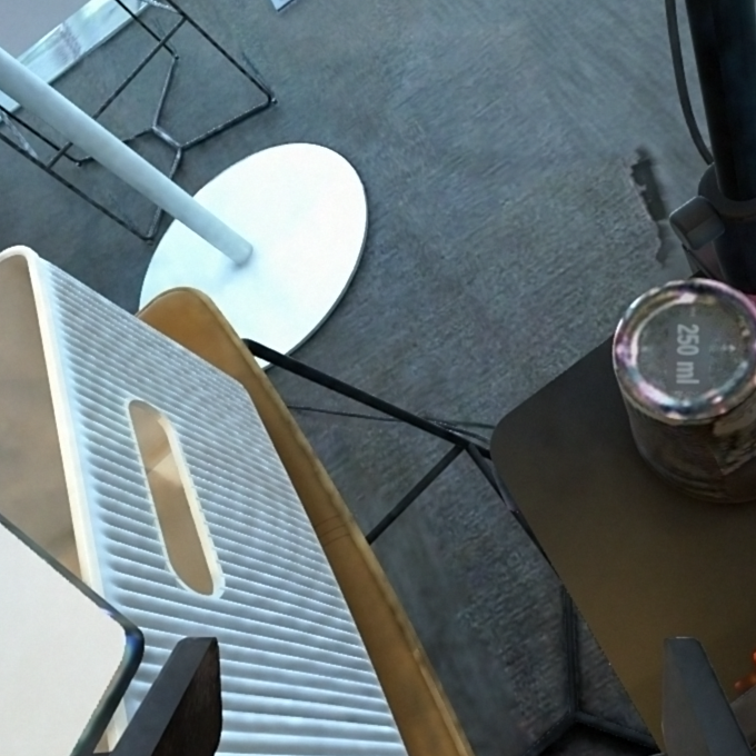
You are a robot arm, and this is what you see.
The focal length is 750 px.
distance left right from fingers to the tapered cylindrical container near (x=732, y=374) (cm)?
Right: 9.2 cm.
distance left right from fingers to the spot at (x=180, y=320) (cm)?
Left: 19.7 cm.
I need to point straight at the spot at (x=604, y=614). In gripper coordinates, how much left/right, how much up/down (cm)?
Right: 5.7 cm, down: 8.1 cm.
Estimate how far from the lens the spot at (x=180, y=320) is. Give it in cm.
51.1 cm.
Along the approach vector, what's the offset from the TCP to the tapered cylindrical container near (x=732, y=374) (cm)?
10.2 cm.
